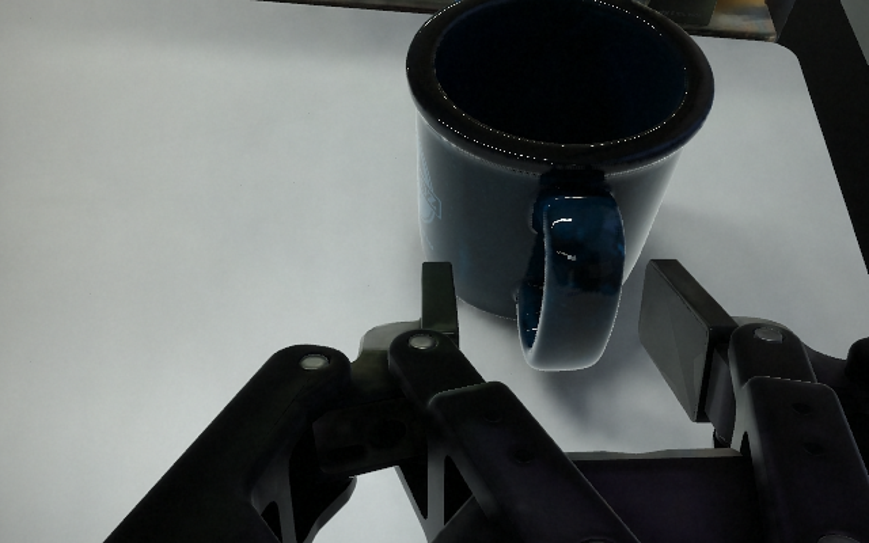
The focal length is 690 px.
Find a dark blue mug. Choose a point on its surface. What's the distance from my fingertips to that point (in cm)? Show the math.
Where the fingertips would meet: at (544, 295), depth: about 17.1 cm
Dark blue mug: at (535, 102), depth: about 30.3 cm
Ahead = object depth - fingertip depth = 30.3 - 17.1 = 13.2 cm
Right of the fingertips: about 1.7 cm
Down from the fingertips: about -8.0 cm
Total distance = sqrt(ahead^2 + right^2 + down^2) = sqrt(13.2^2 + 1.7^2 + (-8.0)^2) = 15.5 cm
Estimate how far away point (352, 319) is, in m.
0.283
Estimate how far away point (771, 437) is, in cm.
9.0
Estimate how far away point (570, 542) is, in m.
0.073
